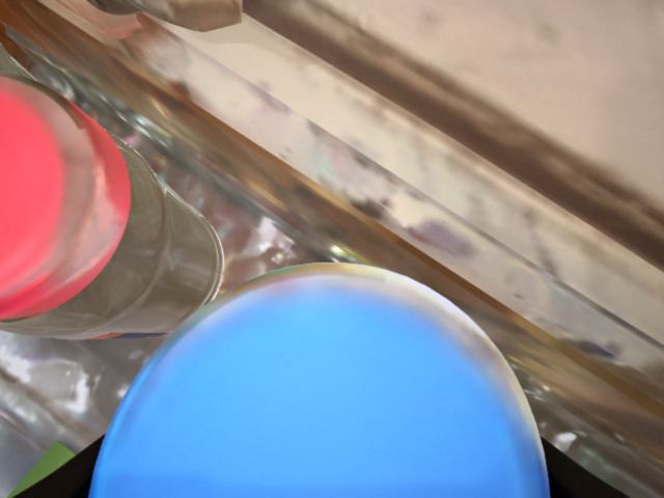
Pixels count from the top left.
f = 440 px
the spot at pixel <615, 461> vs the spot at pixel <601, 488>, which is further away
Comparing the spot at pixel <615, 461> with the spot at pixel <601, 488>, the object at greater depth is the spot at pixel <615, 461>.

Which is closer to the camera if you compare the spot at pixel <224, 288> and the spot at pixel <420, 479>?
Checking the spot at pixel <224, 288> against the spot at pixel <420, 479>, the one with less depth is the spot at pixel <420, 479>.

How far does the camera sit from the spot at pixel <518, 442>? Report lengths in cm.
The distance between the lens and the spot at pixel <518, 442> is 7 cm.

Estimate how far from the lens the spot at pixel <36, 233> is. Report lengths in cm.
The camera's distance to the spot at pixel <36, 233> comes out to 11 cm.

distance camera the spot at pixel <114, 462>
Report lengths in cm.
The scene depth at the spot at pixel <114, 462> is 6 cm.

